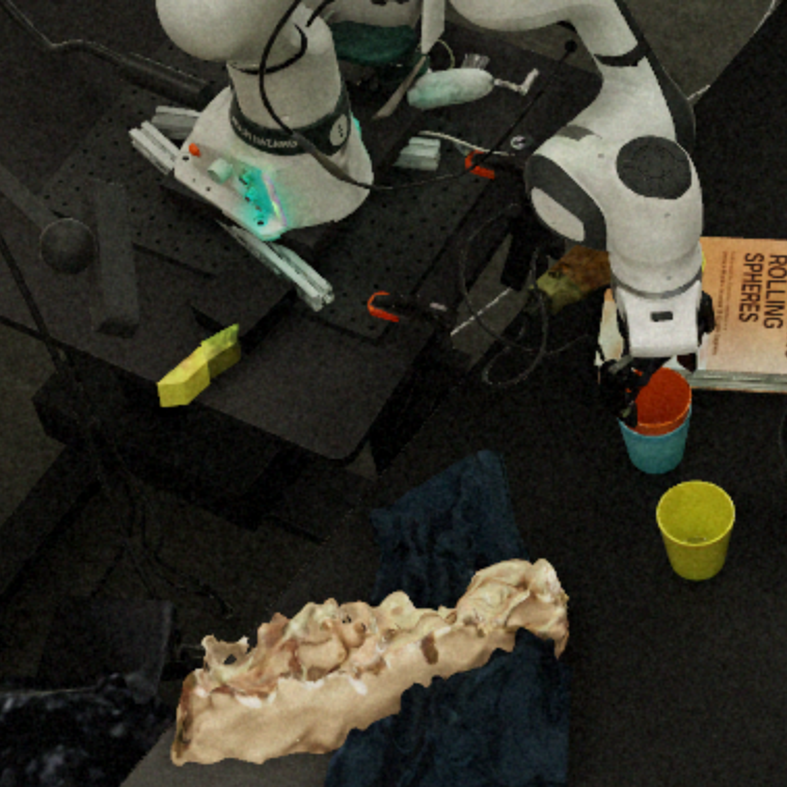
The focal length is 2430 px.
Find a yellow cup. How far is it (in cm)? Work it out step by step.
Location: (688, 507)
Edge pixels: (695, 481), (695, 579)
Size in pixels = 579 - 481 = 98 px
True size ~ 9.9 cm
Depth = focal length * true size / size in pixels = 2430 * 9.9 / 98 = 245.5 cm
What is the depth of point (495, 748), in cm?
230.9
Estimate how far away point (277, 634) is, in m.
2.412
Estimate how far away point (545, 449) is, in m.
2.579
